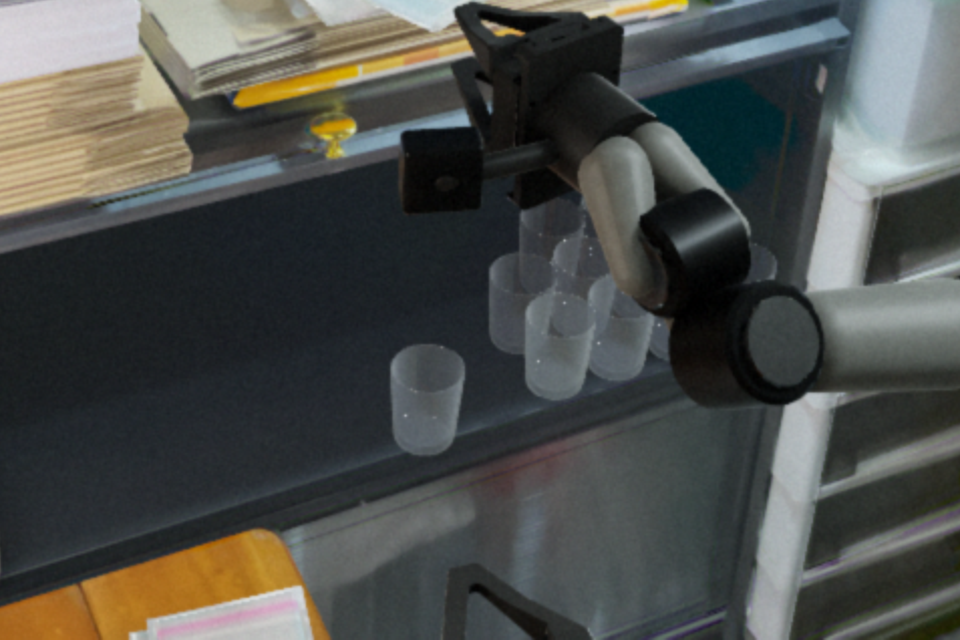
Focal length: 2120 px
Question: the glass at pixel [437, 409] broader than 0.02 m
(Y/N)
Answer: Y

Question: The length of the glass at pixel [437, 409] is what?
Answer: 0.08 m

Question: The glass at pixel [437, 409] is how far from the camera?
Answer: 1.45 m

